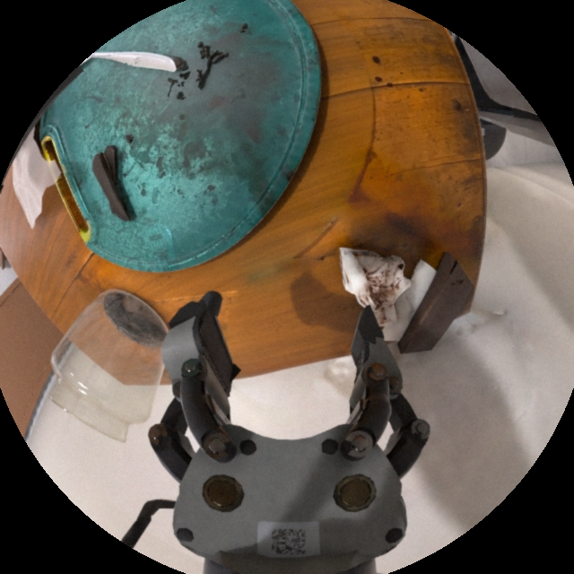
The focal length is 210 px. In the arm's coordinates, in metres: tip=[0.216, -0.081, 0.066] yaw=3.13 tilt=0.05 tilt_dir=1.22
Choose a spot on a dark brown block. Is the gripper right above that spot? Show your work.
Dark brown block: at (443, 293)
Spot straight below the gripper: (291, 256)
Error right in the picture: about 0.154 m
Error up in the picture: about -0.024 m
Picture right, in the arm's axes = (cos(yaw), sin(yaw)) = (cos(3.13), sin(3.13)) = (-1.000, 0.012)
Picture up, in the arm's axes = (-sin(yaw), cos(yaw)) = (-0.012, -1.000)
Move = error right * picture right + error up * picture up = 0.154 * (-1.000, 0.012) + (-0.024) * (-0.012, -1.000) = (-0.154, 0.026) m
New position = tip + move = (0.216, -0.081) + (-0.154, 0.026) = (0.062, -0.055) m
Distance to move = sqrt((-0.154)^2 + 0.026^2) = 0.156 m
Lined up (within 0.02 m)? 0.156 >= 0.02, so no
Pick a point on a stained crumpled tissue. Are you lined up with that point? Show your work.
Stained crumpled tissue: at (373, 288)
Spot straight below the gripper: (291, 256)
Error right in the picture: about 0.076 m
Error up in the picture: about -0.024 m
Picture right, in the arm's axes = (cos(yaw), sin(yaw)) = (cos(3.13), sin(3.13)) = (-1.000, 0.012)
Picture up, in the arm's axes = (-sin(yaw), cos(yaw)) = (-0.012, -1.000)
Move = error right * picture right + error up * picture up = 0.076 * (-1.000, 0.012) + (-0.024) * (-0.012, -1.000) = (-0.076, 0.025) m
New position = tip + move = (0.216, -0.081) + (-0.076, 0.025) = (0.140, -0.056) m
Distance to move = sqrt((-0.076)^2 + 0.025^2) = 0.080 m
Lined up (within 0.02 m)? 0.080 >= 0.02, so no
